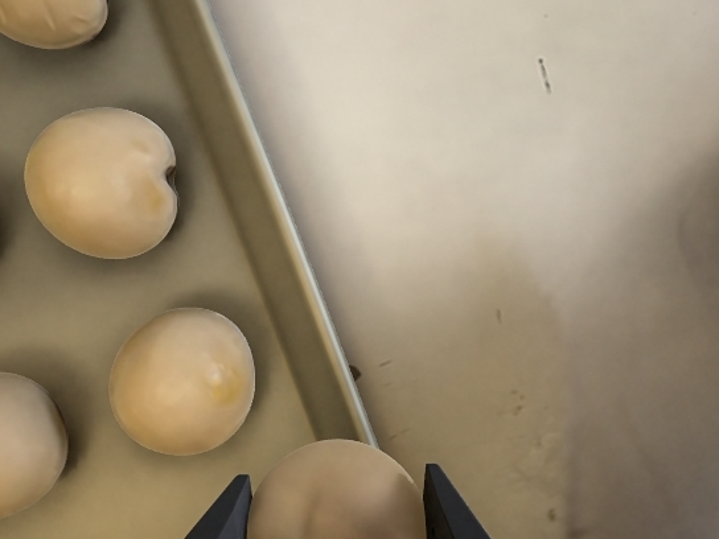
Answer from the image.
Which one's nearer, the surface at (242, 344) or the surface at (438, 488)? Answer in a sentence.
Of the surface at (242, 344) and the surface at (438, 488), the one in front from the camera's view is the surface at (438, 488).
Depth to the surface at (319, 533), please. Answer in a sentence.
The distance from the camera to the surface at (319, 533) is 116 millimeters.
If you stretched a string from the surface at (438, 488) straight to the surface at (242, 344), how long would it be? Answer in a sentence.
The distance of the surface at (438, 488) from the surface at (242, 344) is about 97 millimeters.
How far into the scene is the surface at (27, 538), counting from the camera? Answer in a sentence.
Relative to the camera, the surface at (27, 538) sits at a depth of 201 millimeters.
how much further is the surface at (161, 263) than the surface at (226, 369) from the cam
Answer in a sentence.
Subtracting the depth of the surface at (226, 369) from that of the surface at (161, 263) gives 32 millimeters.
